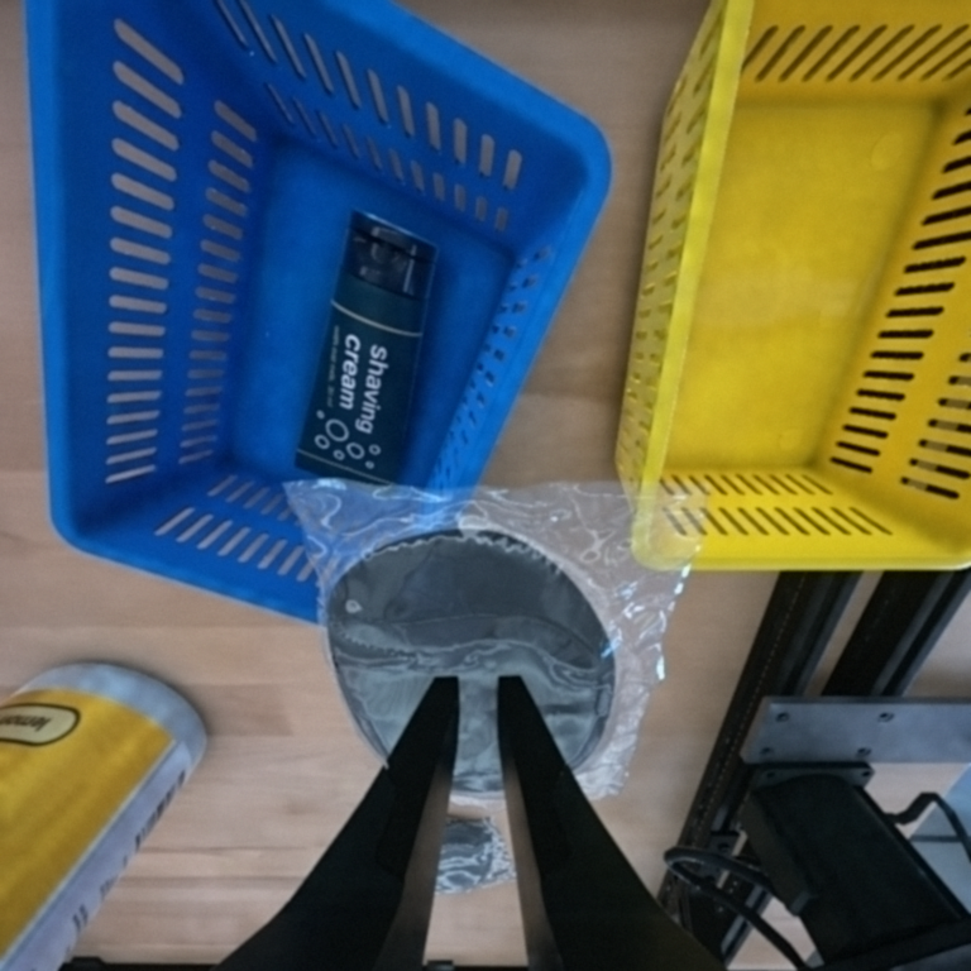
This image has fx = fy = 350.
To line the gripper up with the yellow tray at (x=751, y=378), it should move 11 cm to the right and 8 cm up.
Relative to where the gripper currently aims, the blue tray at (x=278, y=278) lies 8 cm to the left and 11 cm up.
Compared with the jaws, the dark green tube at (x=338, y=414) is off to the left.
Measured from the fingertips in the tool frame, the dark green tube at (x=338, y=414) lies 6 cm to the left, 6 cm up and 6 cm forward.
